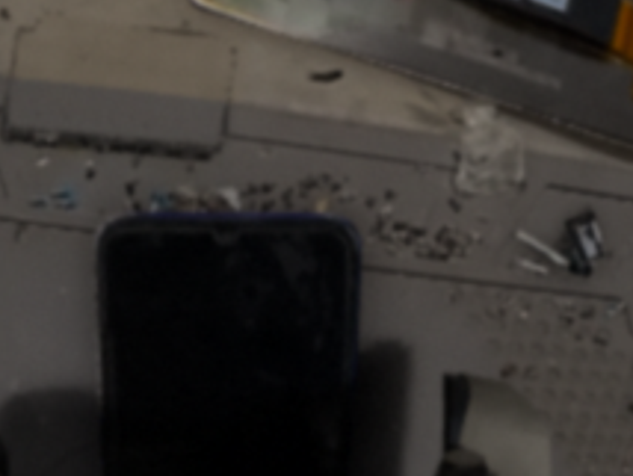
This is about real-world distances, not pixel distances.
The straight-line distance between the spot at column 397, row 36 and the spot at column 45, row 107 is 11 cm.
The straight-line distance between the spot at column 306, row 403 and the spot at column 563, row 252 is 9 cm.
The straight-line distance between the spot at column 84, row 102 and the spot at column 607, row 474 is 22 cm.
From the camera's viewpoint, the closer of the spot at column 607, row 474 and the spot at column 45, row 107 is the spot at column 45, row 107.
